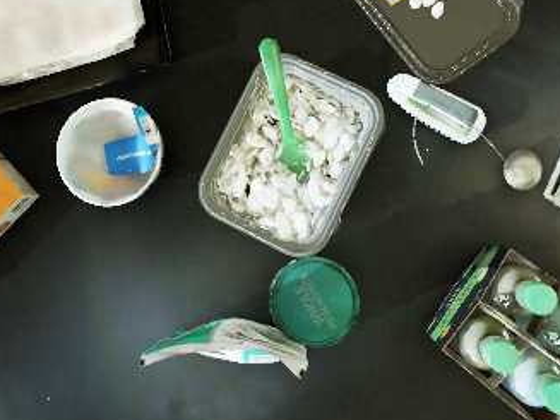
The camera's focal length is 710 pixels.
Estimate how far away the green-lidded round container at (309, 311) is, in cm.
67.9
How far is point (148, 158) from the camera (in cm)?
76.7
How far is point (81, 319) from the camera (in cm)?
79.9
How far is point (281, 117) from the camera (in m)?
0.739
